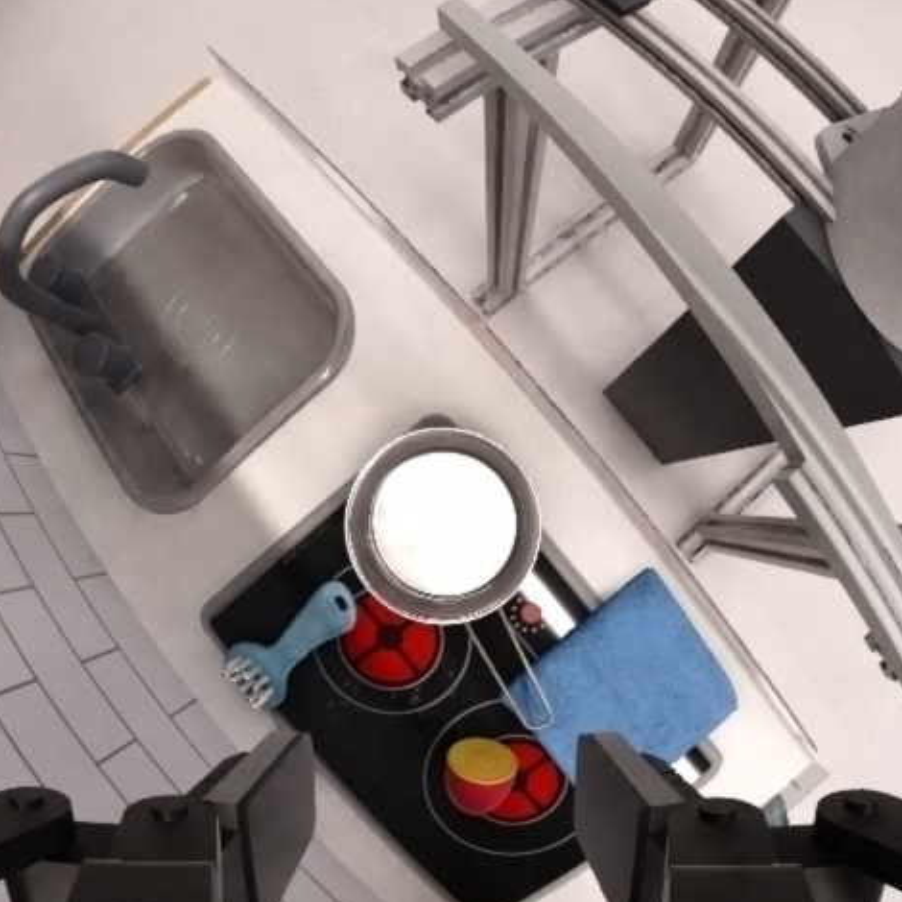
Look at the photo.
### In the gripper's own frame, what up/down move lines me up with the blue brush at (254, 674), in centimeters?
3.1cm down

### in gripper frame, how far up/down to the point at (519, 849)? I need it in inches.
5.8in down

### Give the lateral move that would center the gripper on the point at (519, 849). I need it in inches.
1.7in to the right

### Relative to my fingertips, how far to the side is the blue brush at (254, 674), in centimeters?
11.0cm to the left

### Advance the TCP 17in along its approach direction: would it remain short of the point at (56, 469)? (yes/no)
no

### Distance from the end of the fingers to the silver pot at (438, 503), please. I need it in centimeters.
about 23.3cm

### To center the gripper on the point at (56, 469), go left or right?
left

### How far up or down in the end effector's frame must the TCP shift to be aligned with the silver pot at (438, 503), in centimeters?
6.7cm up

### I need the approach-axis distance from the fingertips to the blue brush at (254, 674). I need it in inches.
about 8.7in

